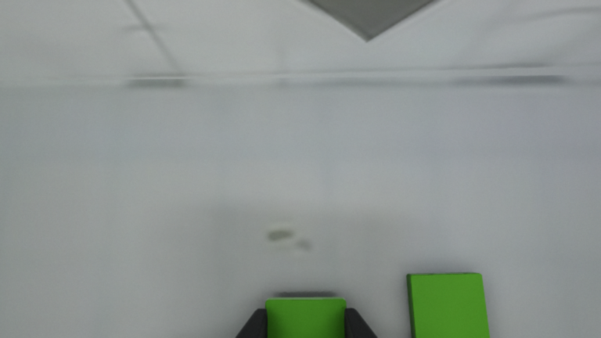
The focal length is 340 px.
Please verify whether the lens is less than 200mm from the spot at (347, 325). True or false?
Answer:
true
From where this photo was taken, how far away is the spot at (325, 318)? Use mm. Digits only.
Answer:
102
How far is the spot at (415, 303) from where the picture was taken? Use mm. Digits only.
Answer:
114
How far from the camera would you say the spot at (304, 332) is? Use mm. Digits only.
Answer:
101
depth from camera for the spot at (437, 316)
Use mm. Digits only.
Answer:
113
